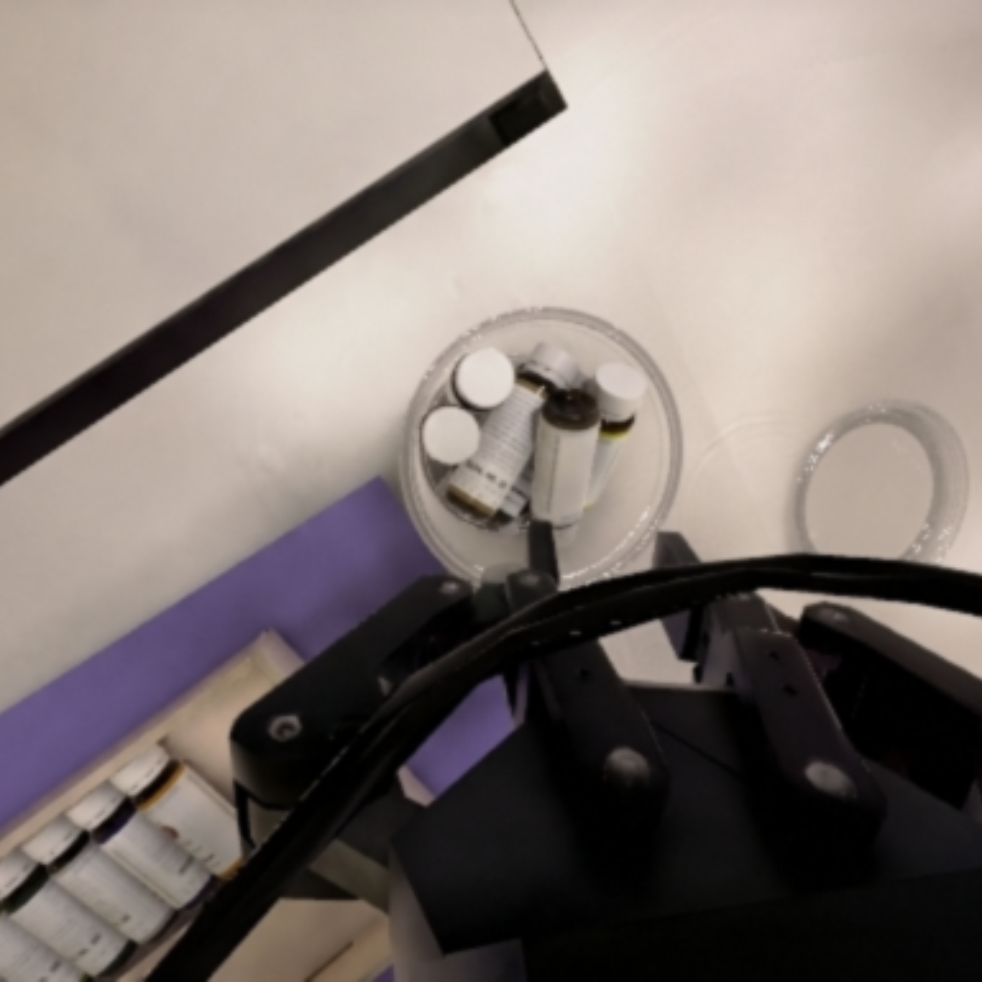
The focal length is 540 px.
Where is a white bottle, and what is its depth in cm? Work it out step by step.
Pixel: (553, 494)
Edges: (534, 454), (592, 462)
Span in pixels = sqrt((592 - 534)^2 + (462 - 454)^2) = 59 px
Real span: about 2.3 cm
Depth = focal length * real span / span in pixels = 540 * 2.3 / 59 = 21.1 cm
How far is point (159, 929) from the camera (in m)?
0.262
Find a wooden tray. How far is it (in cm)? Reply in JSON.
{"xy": [200, 740], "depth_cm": 27.4}
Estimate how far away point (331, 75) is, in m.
0.242
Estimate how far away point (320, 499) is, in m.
0.272
